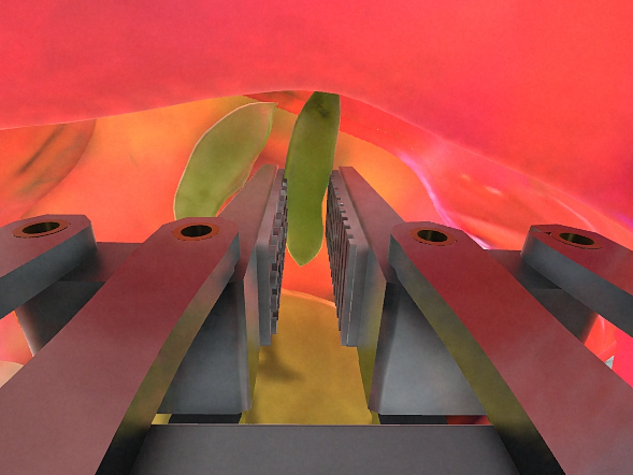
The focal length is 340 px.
Query: Judging from the image, how far is the point at x=296, y=375 from the loose pea pod at pixel x=316, y=116 (m)?
Result: 0.083 meters
Query: Pick the nearer of the point at x=176, y=2 and the loose pea pod at pixel x=316, y=116.
Result: the point at x=176, y=2
Query: What's the range from the camera to the point at x=334, y=405 (m)?
Result: 0.112 meters
Query: Depth of the point at x=363, y=181 from the viewer (m)?
Result: 0.088 meters
Query: nearer the camera? the point at x=229, y=88 or the point at x=296, y=375
Result: the point at x=229, y=88
Query: nearer the camera? the point at x=363, y=354 or the point at x=337, y=114
Result: the point at x=363, y=354
Query: Measure how far the point at x=334, y=405 and the point at x=229, y=88 are from each other. In m, please.
Result: 0.100 meters
